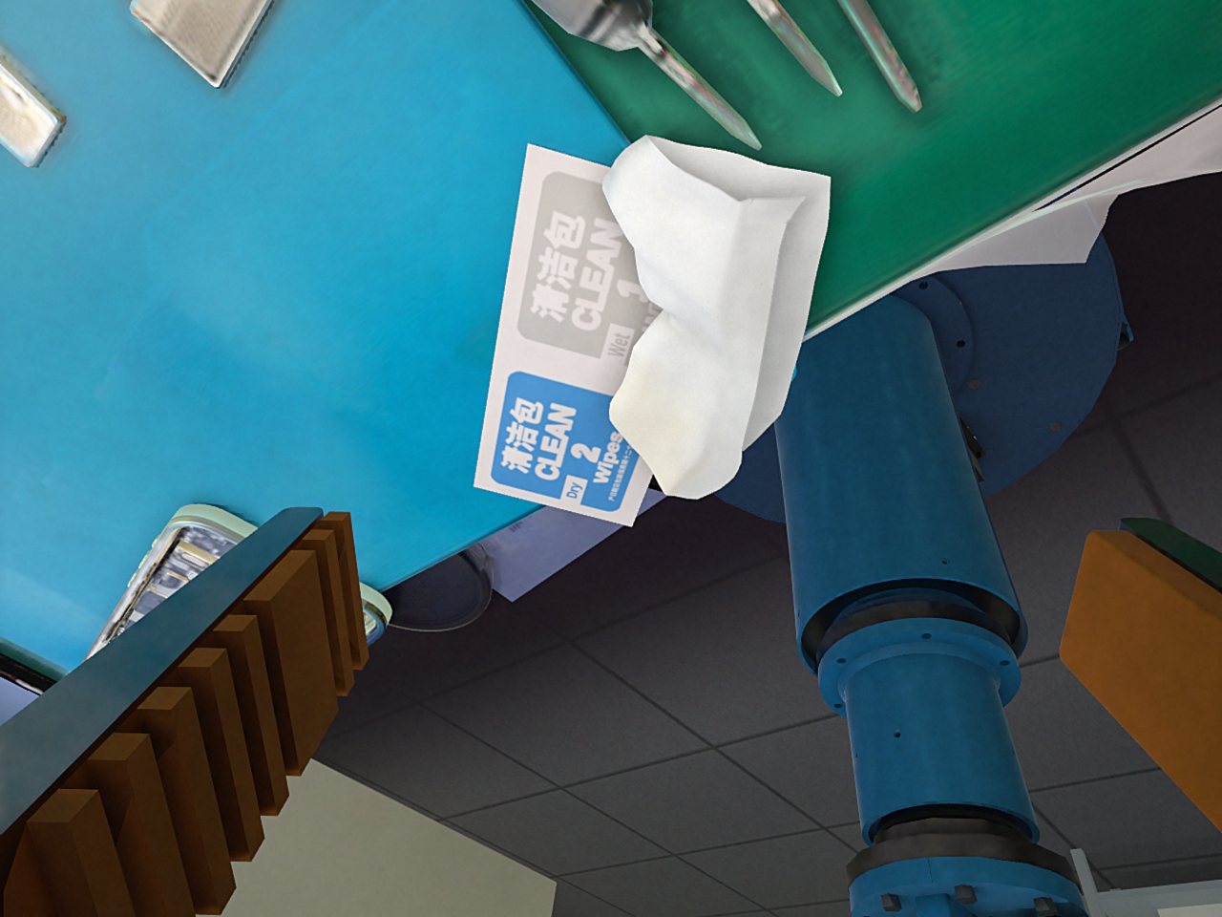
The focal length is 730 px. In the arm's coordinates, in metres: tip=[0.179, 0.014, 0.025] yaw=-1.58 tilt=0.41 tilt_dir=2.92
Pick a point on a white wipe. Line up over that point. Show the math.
White wipe: at (755, 252)
Where the gripper would land: (721, 227)
Error right in the image ≈ 0.007 m
Error up in the image ≈ -0.005 m
Image right, in the arm's axes = (cos(yaw), sin(yaw)) = (cos(-1.58), sin(-1.58)) = (-0.009, -1.000)
Image up, in the arm's axes = (-sin(yaw), cos(yaw)) = (1.000, -0.009)
Move = error right × image right + error up × image up = 0.007 × (-0.009, -1.000) + (-0.005) × (1.000, -0.009) = (-0.005, -0.007) m
Goal = tip + move = (0.179, 0.014) + (-0.005, -0.007) = (0.174, 0.007) m
Distance to move = √((-0.005)² + (-0.007)²) = 0.009 m
Lined up to begin with (within 0.02 m)? 0.009 < 0.02, so yes
